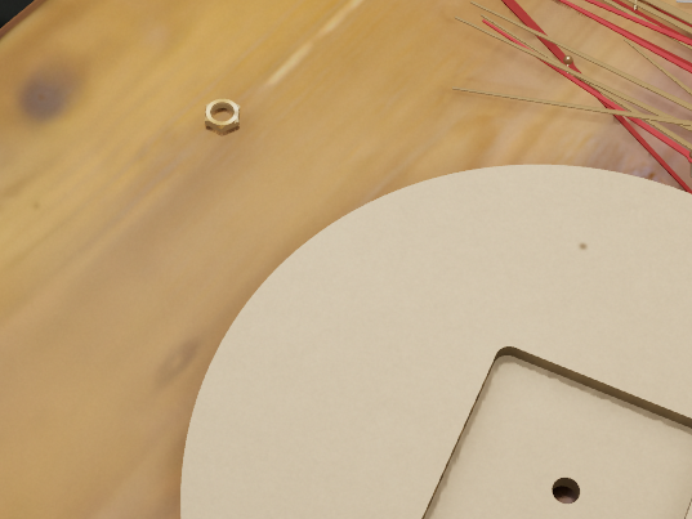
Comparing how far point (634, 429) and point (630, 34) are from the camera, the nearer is point (634, 429).
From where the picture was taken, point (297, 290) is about 460mm away.
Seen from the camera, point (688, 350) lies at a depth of 453mm.
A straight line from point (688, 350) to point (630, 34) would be 124mm long.
